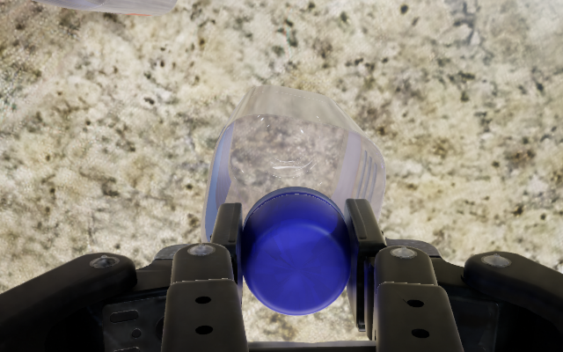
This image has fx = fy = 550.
- estimated depth of the spot at column 417, row 252: 4.6 inches
- the spot at column 49, row 226 distance to camera: 14.7 inches
- point-to-point distance the spot at column 383, row 212–the spot at column 482, row 211: 2.6 inches
- camera range to the spot at column 69, row 167: 14.3 inches
- camera distance the spot at column 482, row 211 minus the spot at column 541, row 342: 10.3 inches
- depth reading for the spot at column 383, row 212: 14.5 inches
- real distance the spot at column 263, row 270 to the spot at column 69, row 167: 10.3 inches
